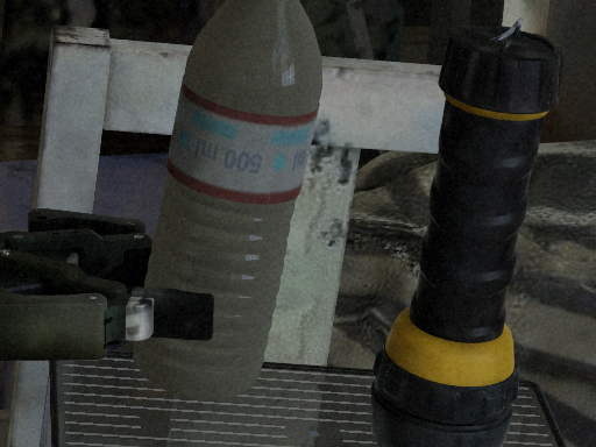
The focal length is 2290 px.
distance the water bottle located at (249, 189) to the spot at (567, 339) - 1.5 feet.
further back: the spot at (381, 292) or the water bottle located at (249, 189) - The spot at (381, 292).
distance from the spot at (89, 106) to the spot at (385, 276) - 1.2 feet.
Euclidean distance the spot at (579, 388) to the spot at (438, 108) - 0.9 feet.
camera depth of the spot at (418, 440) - 3.5 feet.
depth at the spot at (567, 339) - 4.7 feet.
